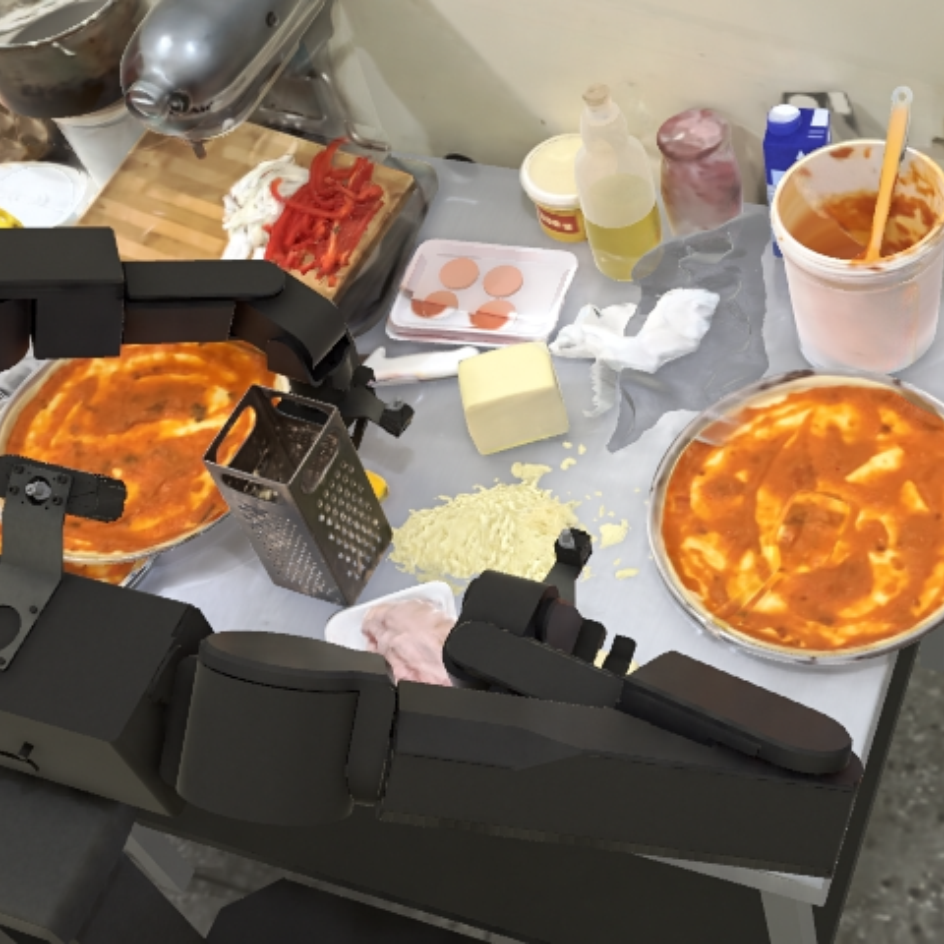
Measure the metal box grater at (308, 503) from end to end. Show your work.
Physical size ≈ 23.5 cm
Opposite edges: (245, 393), (360, 593)
Size in the image = √((360 − 245)² + (593 − 393)²) = 231 px
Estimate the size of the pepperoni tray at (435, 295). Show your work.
Physical size ≈ 19.5 cm
Opposite edges: (403, 281), (566, 297)
Size in the image = √((566 − 403)² + (297 − 281)²) = 164 px
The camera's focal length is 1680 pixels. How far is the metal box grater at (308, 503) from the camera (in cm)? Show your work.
Distance = focal length × physical size / size in the image = 1680 × 23.5 / 231 = 170.9 cm
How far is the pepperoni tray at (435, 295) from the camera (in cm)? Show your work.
Distance = focal length × physical size / size in the image = 1680 × 19.5 / 164 = 199.8 cm
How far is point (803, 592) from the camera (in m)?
1.605
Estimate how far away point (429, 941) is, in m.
2.094
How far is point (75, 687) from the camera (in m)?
1.125
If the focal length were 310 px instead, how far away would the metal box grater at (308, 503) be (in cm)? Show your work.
Distance = focal length × physical size / size in the image = 310 × 23.5 / 231 = 31.5 cm
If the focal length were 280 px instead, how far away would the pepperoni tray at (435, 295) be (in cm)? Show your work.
Distance = focal length × physical size / size in the image = 280 × 19.5 / 164 = 33.3 cm
